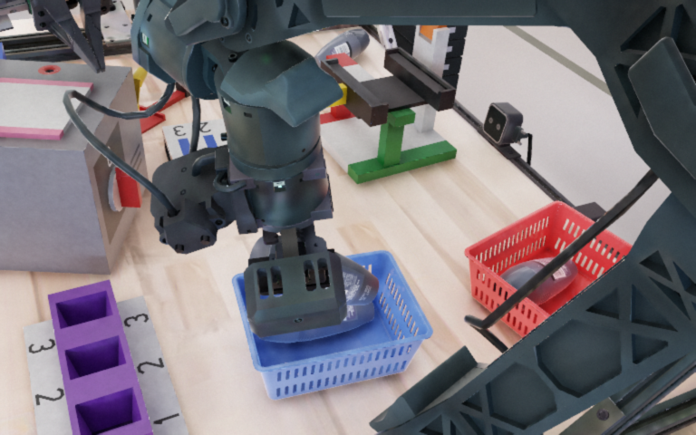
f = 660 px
Quick one: how much further out is the red basket located at (486, 286) than the point at (333, 284)? Answer in mm. Number only.

244

Estimate the camera's range to the point at (482, 349). Answer in mm. Number only.

627

Length of the straight line joining the point at (420, 191) and the red basket located at (486, 286)? Answer in mm. Number only.

206

The point at (415, 189) is how far from the camera? Answer in mm. Number only.

822

Distance of the point at (376, 346) from camera < 1000 mm?

Yes

Depth check: which is nearer the camera, the point at (117, 96) or the point at (502, 349)?

point at (502, 349)

